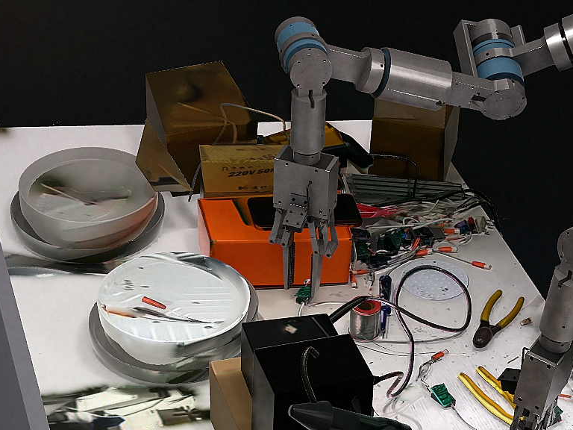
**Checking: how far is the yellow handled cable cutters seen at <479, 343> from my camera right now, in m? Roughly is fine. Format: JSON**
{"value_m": 2.6}

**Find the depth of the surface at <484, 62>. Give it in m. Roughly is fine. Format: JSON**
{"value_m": 2.7}

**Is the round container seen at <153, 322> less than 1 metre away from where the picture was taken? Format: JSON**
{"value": false}

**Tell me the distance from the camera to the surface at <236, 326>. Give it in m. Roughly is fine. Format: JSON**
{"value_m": 2.5}

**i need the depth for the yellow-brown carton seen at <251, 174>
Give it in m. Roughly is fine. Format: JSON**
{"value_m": 2.8}

